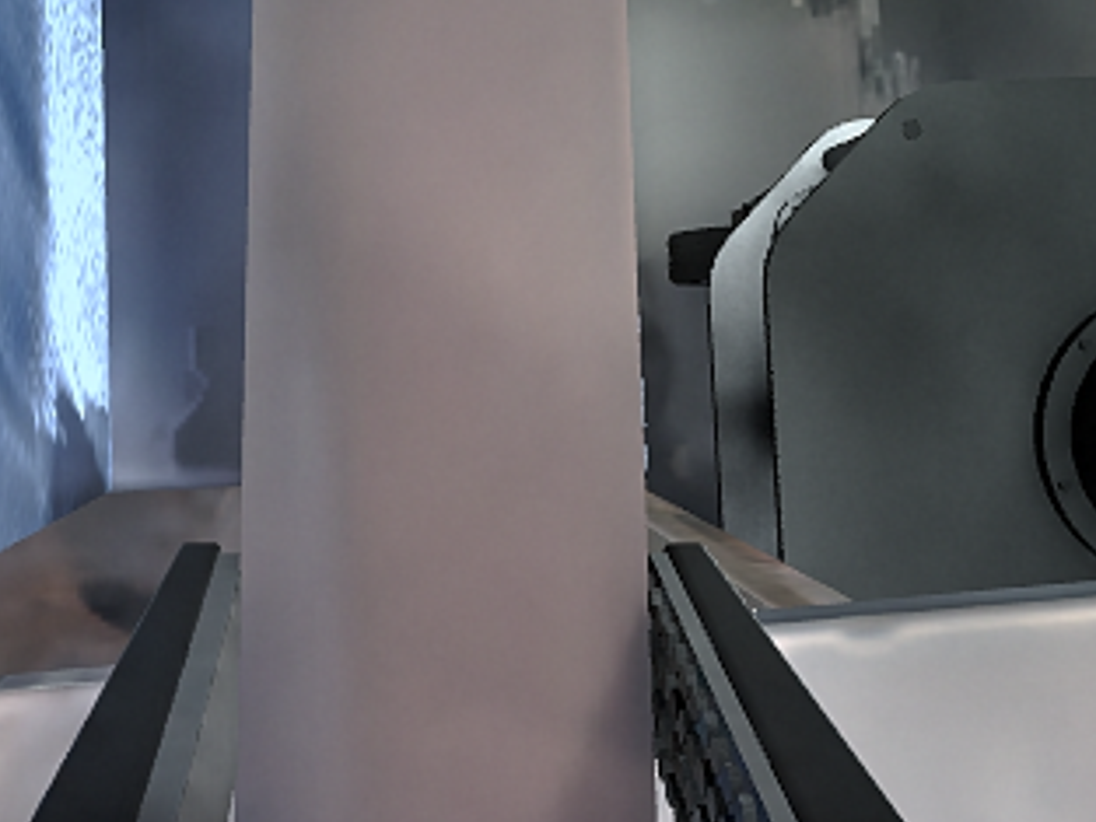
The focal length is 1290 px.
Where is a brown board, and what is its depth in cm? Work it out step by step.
Pixel: (432, 43)
Edges: (249, 225), (633, 225)
Apparent span = 633 - 249 = 384 px
Real span ≈ 4.5 cm
Distance from the camera = focal length * real span / apparent span = 1290 * 4.5 / 384 = 15.1 cm
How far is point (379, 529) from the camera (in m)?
0.143
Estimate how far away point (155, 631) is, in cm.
12.6
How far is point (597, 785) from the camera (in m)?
0.137
